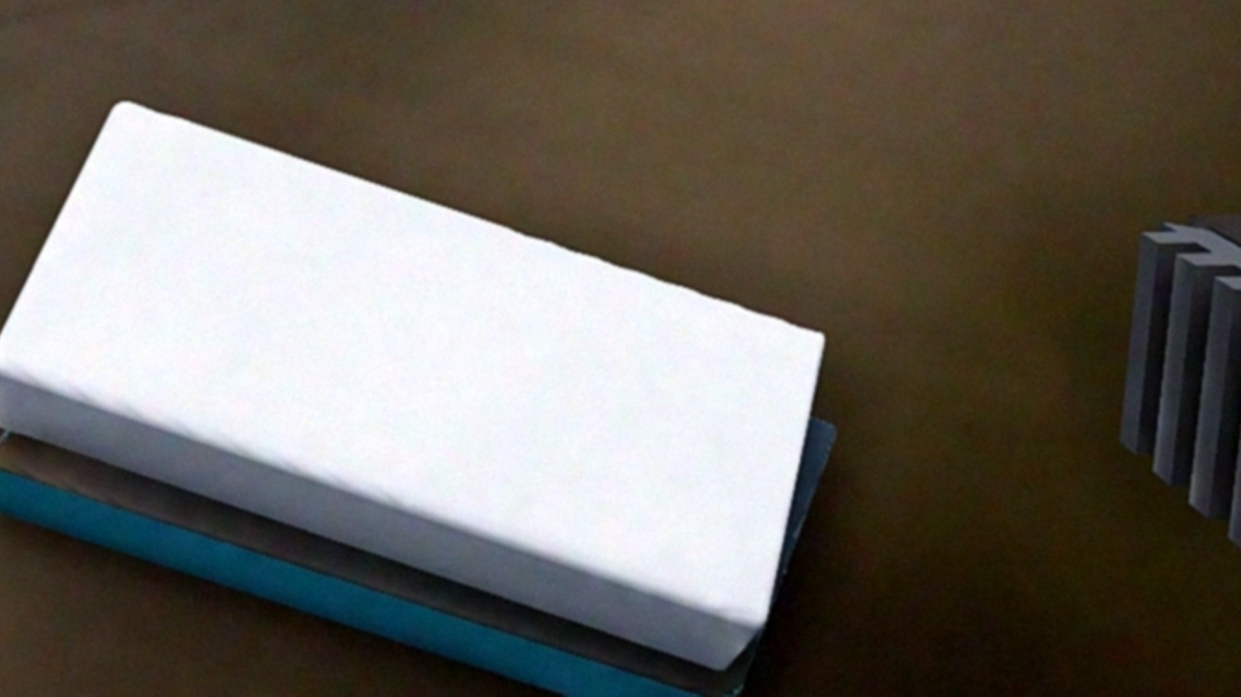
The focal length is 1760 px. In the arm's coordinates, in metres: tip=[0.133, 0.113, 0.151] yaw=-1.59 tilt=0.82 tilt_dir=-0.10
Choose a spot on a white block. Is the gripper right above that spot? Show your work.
White block: pixel (596, 474)
Spot straight below the gripper: below the image
Gap right in the image ≈ 0.047 m
Gap up in the image ≈ 0.045 m
Image right, in the arm's axes = (cos(yaw), sin(yaw)) = (cos(-1.59), sin(-1.59)) = (-0.019, -1.000)
Image up, in the arm's axes = (-sin(yaw), cos(yaw)) = (1.000, -0.019)
Move = gap right × image right + gap up × image up = 0.047 × (-0.019, -1.000) + 0.045 × (1.000, -0.019) = (0.044, -0.048) m
Goal = tip + move = (0.133, 0.113) + (0.044, -0.048) = (0.177, 0.065) m
Distance to move = √(0.044² + (-0.048)²) = 0.065 m
Lined up (within 0.02 m)? 0.065 ≥ 0.02, so no
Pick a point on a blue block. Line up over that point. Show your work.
Blue block: pixel (89, 507)
Spot straight below the gripper: below the image
Gap right in the image ≈ -0.019 m
Gap up in the image ≈ 0.049 m
Image right, in the arm's axes = (cos(yaw), sin(yaw)) = (cos(-1.59), sin(-1.59)) = (-0.019, -1.000)
Image up, in the arm's axes = (-sin(yaw), cos(yaw)) = (1.000, -0.019)
Move = gap right × image right + gap up × image up = -0.019 × (-0.019, -1.000) + 0.049 × (1.000, -0.019) = (0.049, 0.018) m
Goal = tip + move = (0.133, 0.113) + (0.049, 0.018) = (0.182, 0.131) m
Distance to move = √(0.049² + 0.018²) = 0.052 m
Lined up to begin with (within 0.02 m)? 0.052 ≥ 0.02, so no
